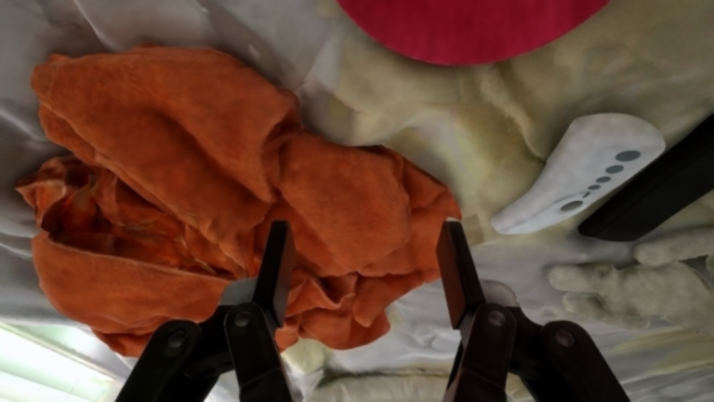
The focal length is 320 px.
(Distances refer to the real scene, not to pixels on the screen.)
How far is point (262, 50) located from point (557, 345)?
7.45 inches

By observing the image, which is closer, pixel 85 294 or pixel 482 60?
pixel 482 60

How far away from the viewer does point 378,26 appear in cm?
16.3

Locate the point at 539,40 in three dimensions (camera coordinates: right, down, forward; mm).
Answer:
(83, -73, 146)

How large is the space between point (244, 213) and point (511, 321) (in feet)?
0.619

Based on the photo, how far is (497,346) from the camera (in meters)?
0.093

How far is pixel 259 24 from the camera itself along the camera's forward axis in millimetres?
173

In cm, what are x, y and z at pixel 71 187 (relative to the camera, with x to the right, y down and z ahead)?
(-22.3, -1.0, 25.1)

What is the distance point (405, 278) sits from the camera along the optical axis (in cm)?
41.2

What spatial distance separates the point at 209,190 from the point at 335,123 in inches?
3.58

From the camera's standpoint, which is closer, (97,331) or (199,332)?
(199,332)

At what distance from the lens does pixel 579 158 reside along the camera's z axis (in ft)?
0.669

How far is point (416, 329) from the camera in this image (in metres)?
0.556

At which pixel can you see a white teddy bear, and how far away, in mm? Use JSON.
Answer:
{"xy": [636, 293], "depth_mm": 350}

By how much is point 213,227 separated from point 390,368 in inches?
25.11

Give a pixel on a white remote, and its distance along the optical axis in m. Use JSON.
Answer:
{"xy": [553, 196], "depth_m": 0.233}

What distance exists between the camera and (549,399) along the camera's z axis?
104 mm

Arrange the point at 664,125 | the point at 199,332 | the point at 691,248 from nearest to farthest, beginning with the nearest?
the point at 199,332 < the point at 664,125 < the point at 691,248

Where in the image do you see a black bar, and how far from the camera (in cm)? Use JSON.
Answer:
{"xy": [681, 186], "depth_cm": 25.8}

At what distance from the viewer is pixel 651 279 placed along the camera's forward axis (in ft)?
1.122
